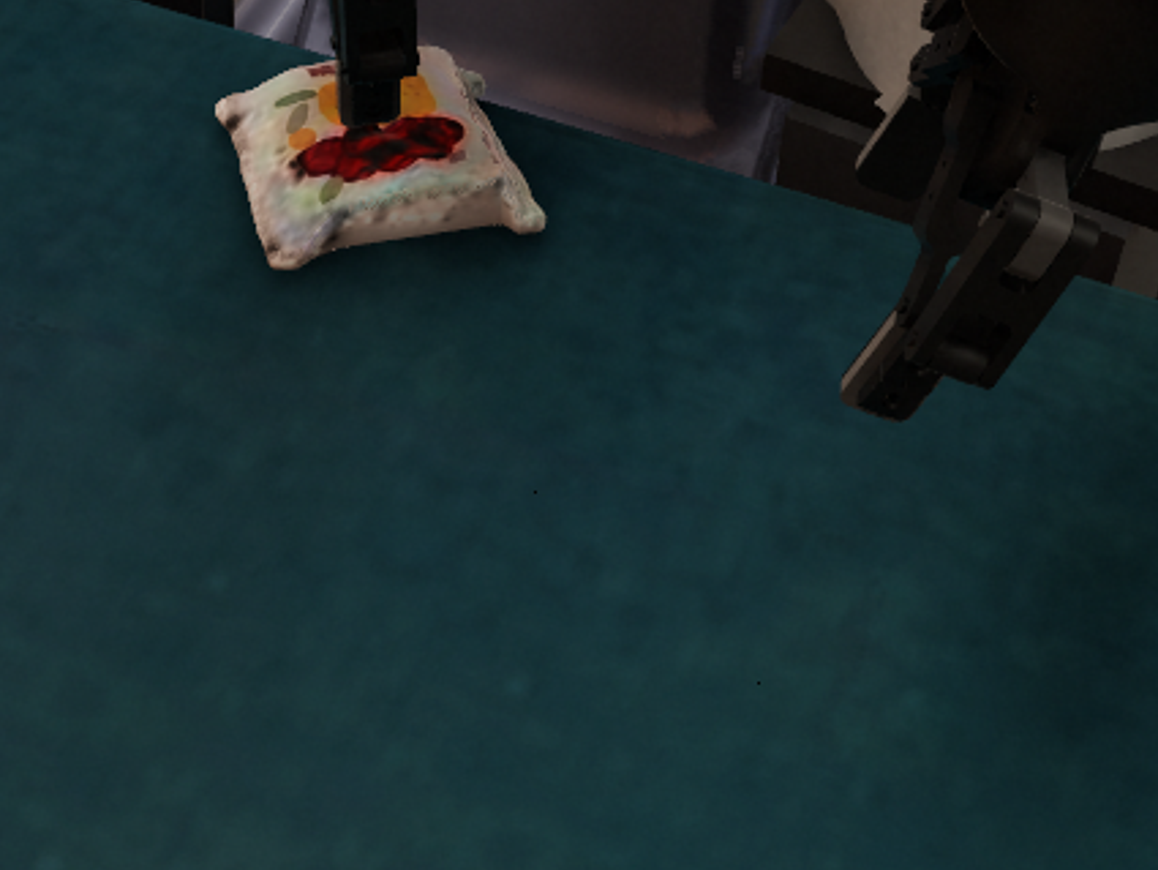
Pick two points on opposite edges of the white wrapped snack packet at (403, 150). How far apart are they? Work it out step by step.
True size ≈ 9.8 cm
Opposite edges: (242, 176), (496, 136)
Size in pixels = √((496 - 242)² + (176 - 136)²) = 257 px
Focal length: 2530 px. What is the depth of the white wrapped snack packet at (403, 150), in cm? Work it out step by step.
Depth = focal length × true size / size in pixels = 2530 × 9.8 / 257 = 96.5 cm
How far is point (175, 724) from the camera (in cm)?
81.3
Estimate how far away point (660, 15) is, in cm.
116.1
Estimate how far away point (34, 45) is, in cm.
102.4
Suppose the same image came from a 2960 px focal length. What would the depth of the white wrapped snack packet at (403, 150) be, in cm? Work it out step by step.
Depth = focal length × true size / size in pixels = 2960 × 9.8 / 257 = 112.9 cm
